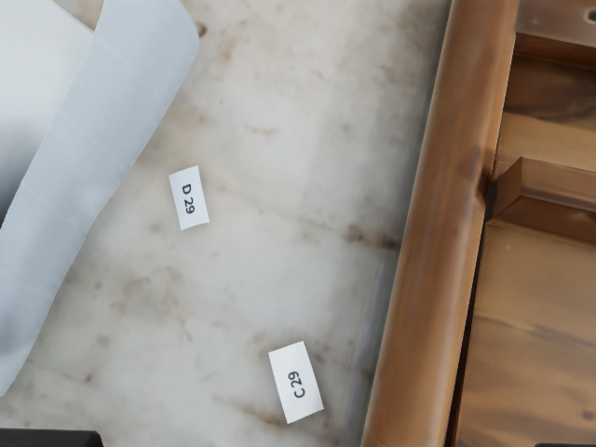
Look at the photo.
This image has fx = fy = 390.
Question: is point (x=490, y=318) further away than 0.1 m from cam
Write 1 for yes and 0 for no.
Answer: 1

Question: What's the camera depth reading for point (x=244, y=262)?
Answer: 0.242 m, roughly.

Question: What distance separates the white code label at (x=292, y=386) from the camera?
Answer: Approximately 0.225 m.

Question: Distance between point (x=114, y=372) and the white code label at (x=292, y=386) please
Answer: Approximately 0.107 m.

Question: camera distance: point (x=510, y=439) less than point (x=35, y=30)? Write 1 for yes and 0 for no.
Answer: 1

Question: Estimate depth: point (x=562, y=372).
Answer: Close to 0.190 m.

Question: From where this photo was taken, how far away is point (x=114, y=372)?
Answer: The depth is 0.234 m.

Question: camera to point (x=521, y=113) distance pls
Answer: It's roughly 0.228 m from the lens.

